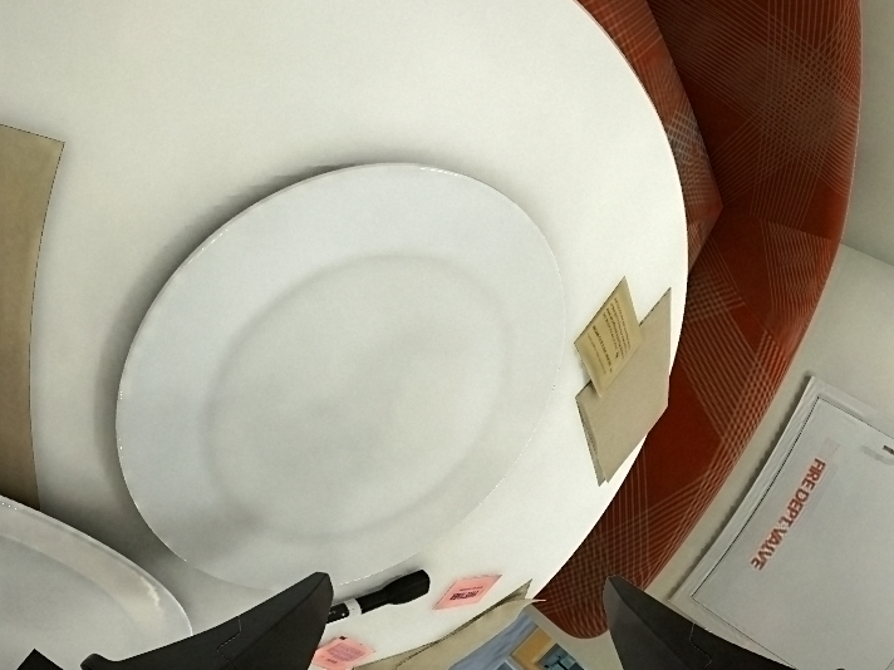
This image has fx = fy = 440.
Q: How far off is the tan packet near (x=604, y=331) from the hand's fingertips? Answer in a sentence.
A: Measured from the fingertips, the tan packet near (x=604, y=331) is 16.7 cm away.
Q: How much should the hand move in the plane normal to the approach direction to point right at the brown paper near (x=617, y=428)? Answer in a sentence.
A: The in-plane displacement from the gripper axis to the brown paper near (x=617, y=428) amounts to 11.3 cm right and 5.5 cm down.
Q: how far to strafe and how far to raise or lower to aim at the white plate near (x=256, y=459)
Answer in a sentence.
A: In the plane normal to the approach direction, the tool must move to align with the white plate near (x=256, y=459) by 7.2 cm left and 2.9 cm up.
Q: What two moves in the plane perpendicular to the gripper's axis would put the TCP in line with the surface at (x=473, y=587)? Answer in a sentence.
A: The alignment correction needed for the surface at (x=473, y=587) in the gripper frame is 0.1 cm left and 16.3 cm down.
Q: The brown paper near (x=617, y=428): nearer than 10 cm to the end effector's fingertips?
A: No
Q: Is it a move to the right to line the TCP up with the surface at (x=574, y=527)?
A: Yes
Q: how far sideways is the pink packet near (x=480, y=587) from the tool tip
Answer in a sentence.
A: The left/right displacement of the pink packet near (x=480, y=587) relative to the tool tip is 0.4 cm right.
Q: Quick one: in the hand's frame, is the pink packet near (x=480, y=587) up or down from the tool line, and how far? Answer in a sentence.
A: For the arm to point straight at the pink packet near (x=480, y=587), its up/down shift in the gripper's frame is 17.0 cm down.
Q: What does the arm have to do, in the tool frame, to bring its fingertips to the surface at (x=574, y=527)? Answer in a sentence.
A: In the gripper's frame, the offset from the fingertips to the surface at (x=574, y=527) is 9.6 cm right, 18.1 cm down and 23.9 cm forward.
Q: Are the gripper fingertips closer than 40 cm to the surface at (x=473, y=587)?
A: Yes
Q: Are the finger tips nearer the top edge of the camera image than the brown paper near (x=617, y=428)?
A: No.
